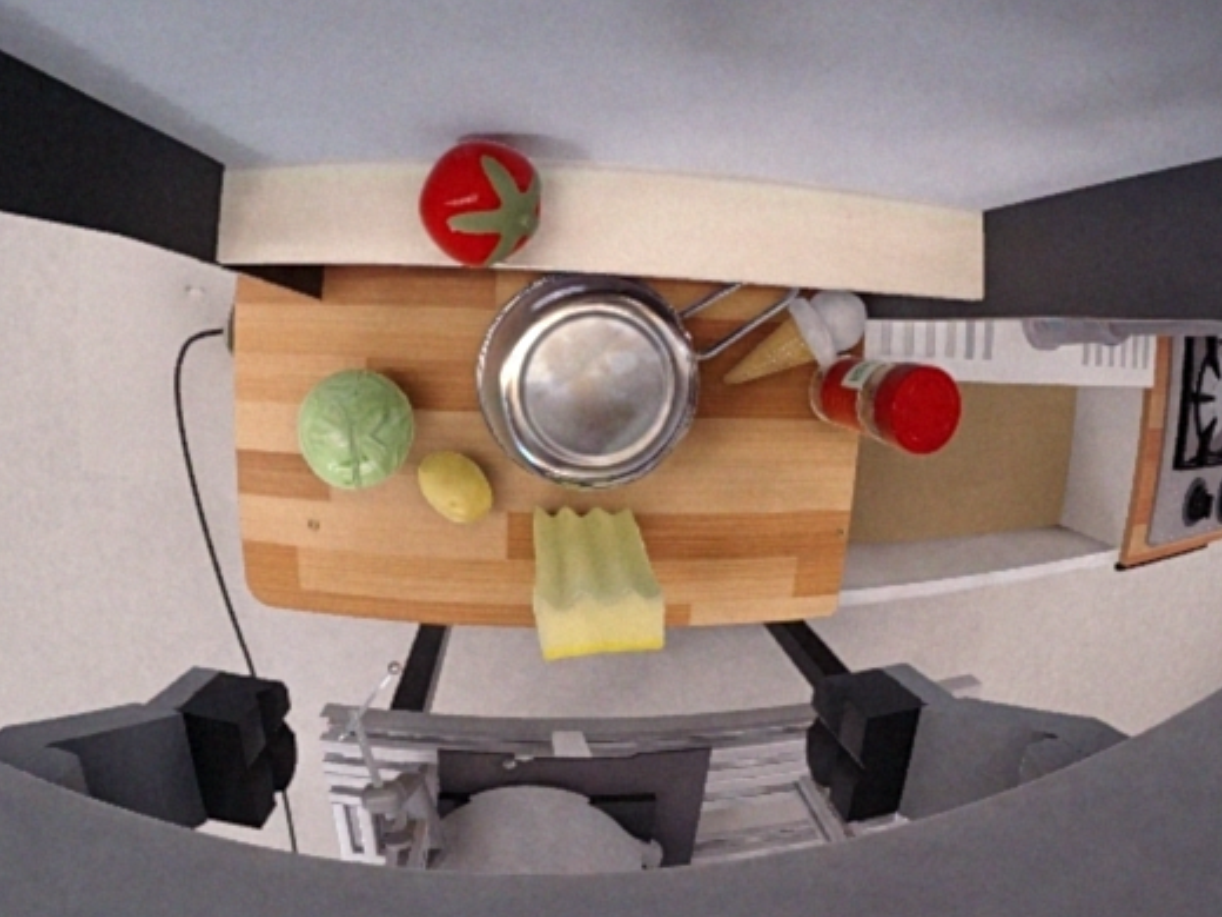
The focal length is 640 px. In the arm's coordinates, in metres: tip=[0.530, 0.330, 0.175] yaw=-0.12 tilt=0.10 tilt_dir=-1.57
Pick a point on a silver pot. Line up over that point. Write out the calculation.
Silver pot: pixel (612, 358)
Spot straight below the gripper: (538, 444)
Gap right in the image: about 0.035 m
Gap up in the image: about 0.044 m
Image right, in the arm's axes = (cos(yaw), sin(yaw)) = (cos(-0.12), sin(-0.12)) = (0.993, -0.120)
Image up, in the arm's axes = (-sin(yaw), cos(yaw)) = (0.120, 0.993)
Move = gap right * image right + gap up * image up = 0.035 * (0.993, -0.120) + 0.044 * (0.120, 0.993) = (0.040, 0.039) m
Goal = tip + move = (0.530, 0.330) + (0.040, 0.039) = (0.570, 0.369) m
Distance to move = sqrt(0.040^2 + 0.039^2) = 0.056 m
Lined up before moving (within 0.02 m)? 0.056 >= 0.02, so no
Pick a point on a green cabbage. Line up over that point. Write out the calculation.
Green cabbage: pixel (365, 431)
Spot straight below the gripper: (538, 444)
Gap right in the image: about -0.086 m
Gap up in the image: about 0.007 m
Image right, in the arm's axes = (cos(yaw), sin(yaw)) = (cos(-0.12), sin(-0.12)) = (0.993, -0.120)
Image up, in the arm's axes = (-sin(yaw), cos(yaw)) = (0.120, 0.993)
Move = gap right * image right + gap up * image up = -0.086 * (0.993, -0.120) + 0.007 * (0.120, 0.993) = (-0.085, 0.017) m
Goal = tip + move = (0.530, 0.330) + (-0.085, 0.017) = (0.445, 0.347) m
Distance to move = sqrt((-0.085)^2 + 0.017^2) = 0.087 m
Lined up before moving (within 0.02 m)? 0.087 >= 0.02, so no
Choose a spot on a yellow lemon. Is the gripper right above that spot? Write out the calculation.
Yellow lemon: pixel (454, 499)
Spot straight below the gripper: (538, 444)
Gap right in the image: about -0.045 m
Gap up in the image: about -0.034 m
Image right, in the arm's axes = (cos(yaw), sin(yaw)) = (cos(-0.12), sin(-0.12)) = (0.993, -0.120)
Image up, in the arm's axes = (-sin(yaw), cos(yaw)) = (0.120, 0.993)
Move = gap right * image right + gap up * image up = -0.045 * (0.993, -0.120) + (-0.034) * (0.120, 0.993) = (-0.049, -0.028) m
Goal = tip + move = (0.530, 0.330) + (-0.049, -0.028) = (0.481, 0.302) m
Distance to move = sqrt((-0.049)^2 + (-0.028)^2) = 0.056 m
Lined up (within 0.02 m)? 0.056 >= 0.02, so no
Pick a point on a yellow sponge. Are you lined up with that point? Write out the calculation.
Yellow sponge: pixel (598, 556)
Spot straight below the gripper: (538, 444)
Gap right in the image: about 0.029 m
Gap up in the image: about -0.055 m
Image right, in the arm's axes = (cos(yaw), sin(yaw)) = (cos(-0.12), sin(-0.12)) = (0.993, -0.120)
Image up, in the arm's axes = (-sin(yaw), cos(yaw)) = (0.120, 0.993)
Move = gap right * image right + gap up * image up = 0.029 * (0.993, -0.120) + (-0.055) * (0.120, 0.993) = (0.022, -0.058) m
Goal = tip + move = (0.530, 0.330) + (0.022, -0.058) = (0.552, 0.272) m
Distance to move = sqrt(0.022^2 + (-0.058)^2) = 0.062 m
Lined up (within 0.02 m)? 0.062 >= 0.02, so no
